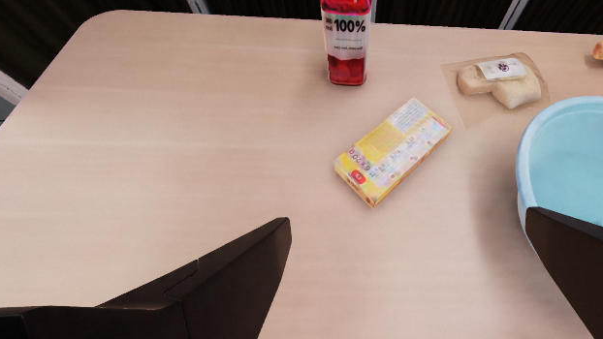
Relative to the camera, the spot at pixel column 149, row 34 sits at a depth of 0.540 meters.
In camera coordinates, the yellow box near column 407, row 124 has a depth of 0.357 meters.
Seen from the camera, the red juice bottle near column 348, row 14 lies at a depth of 0.311 meters.
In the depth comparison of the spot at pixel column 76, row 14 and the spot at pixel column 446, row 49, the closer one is the spot at pixel column 446, row 49.
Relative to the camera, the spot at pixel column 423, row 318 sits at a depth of 0.296 meters.
